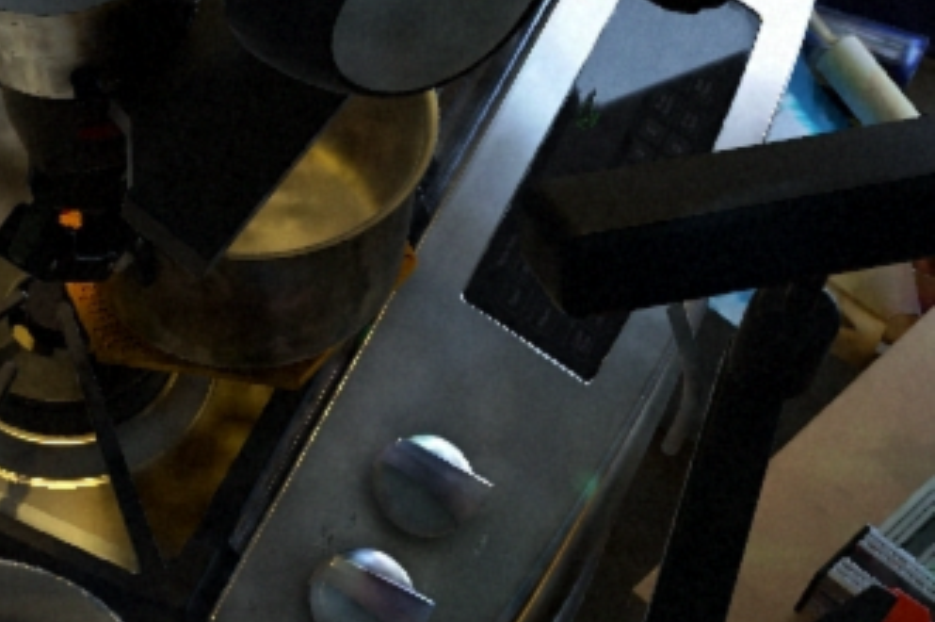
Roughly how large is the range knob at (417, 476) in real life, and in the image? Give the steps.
Actual size ≈ 5.2 cm
Opposite edges: (387, 444), (460, 522)
Size in the image = sqrt((460 - 387)^2 + (522 - 444)^2) = 107 px
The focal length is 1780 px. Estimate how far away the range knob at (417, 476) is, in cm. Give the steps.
Distance from the camera = focal length * actual size / size in the image = 1780 * 5.2 / 107 = 86.5 cm
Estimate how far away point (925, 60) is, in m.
2.11
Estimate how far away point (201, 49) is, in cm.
62.2
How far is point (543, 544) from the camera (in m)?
0.88
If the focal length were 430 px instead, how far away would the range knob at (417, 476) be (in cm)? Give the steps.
Distance from the camera = focal length * actual size / size in the image = 430 * 5.2 / 107 = 20.9 cm
